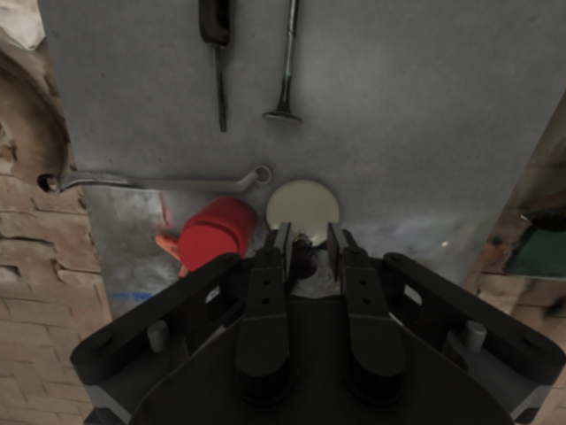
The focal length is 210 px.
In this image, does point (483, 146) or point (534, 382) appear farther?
point (483, 146)

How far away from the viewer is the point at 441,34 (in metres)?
0.180

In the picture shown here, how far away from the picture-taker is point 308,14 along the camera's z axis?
0.621 feet

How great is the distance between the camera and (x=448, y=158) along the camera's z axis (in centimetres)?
21.6

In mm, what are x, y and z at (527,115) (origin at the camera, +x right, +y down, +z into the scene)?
(249, -98, 191)

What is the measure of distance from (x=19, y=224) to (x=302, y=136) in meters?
0.941

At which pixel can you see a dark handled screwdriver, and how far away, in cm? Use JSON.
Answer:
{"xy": [217, 11], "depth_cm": 17.5}

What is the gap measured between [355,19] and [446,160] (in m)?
0.165

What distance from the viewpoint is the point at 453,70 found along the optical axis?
188mm

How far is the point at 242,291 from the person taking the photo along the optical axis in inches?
4.08

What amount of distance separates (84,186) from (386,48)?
13.87 inches

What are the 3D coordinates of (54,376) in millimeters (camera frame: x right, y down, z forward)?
(-924, 677, 992)

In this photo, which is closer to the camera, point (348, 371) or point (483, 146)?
point (348, 371)

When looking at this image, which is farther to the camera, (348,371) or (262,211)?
(262,211)

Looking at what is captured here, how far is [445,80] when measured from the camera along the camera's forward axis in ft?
0.629

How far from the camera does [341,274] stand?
0.105 metres

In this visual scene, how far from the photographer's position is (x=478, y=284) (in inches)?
23.13

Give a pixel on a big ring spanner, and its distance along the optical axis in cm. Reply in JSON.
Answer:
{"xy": [172, 183], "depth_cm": 24.7}

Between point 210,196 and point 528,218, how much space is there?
0.725 meters
